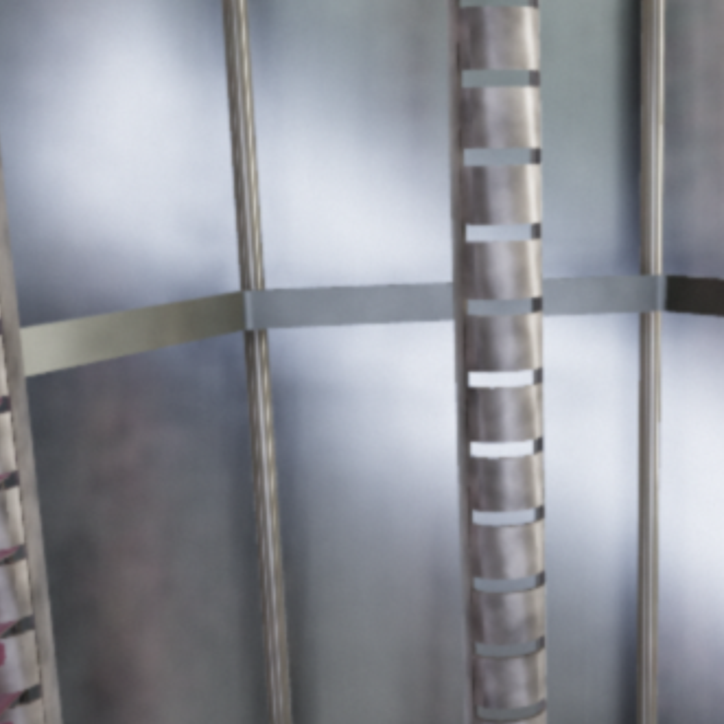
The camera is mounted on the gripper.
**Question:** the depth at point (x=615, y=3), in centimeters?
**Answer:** Point (x=615, y=3) has a depth from the camera of 23.7 cm.

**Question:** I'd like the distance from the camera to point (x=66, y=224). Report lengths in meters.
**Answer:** From the lens, point (x=66, y=224) is about 0.240 m away.

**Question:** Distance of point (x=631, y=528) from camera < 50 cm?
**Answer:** Yes

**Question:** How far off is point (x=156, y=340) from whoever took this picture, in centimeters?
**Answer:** Seen from the camera, point (x=156, y=340) lies at a depth of 21.5 cm.

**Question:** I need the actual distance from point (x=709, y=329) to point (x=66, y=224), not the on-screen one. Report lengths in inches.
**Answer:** The distance from point (x=709, y=329) to point (x=66, y=224) is 5.6 in.

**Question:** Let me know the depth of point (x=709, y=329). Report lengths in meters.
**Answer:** Looking through the camera, point (x=709, y=329) is about 0.252 m away.

